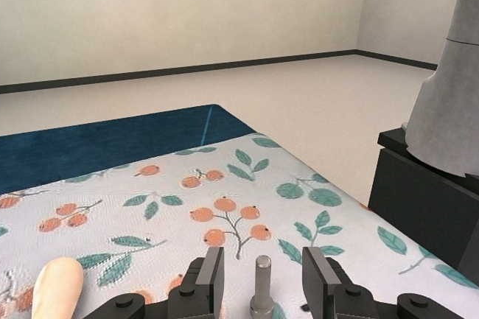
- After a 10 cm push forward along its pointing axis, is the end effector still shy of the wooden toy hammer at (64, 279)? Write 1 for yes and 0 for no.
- 0
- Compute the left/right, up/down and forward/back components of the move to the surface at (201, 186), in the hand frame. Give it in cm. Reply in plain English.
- That's 6.0 cm left, 0.0 cm up and 20.1 cm forward.
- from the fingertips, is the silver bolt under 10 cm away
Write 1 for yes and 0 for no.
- 1
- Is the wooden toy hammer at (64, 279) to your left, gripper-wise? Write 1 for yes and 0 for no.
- 1
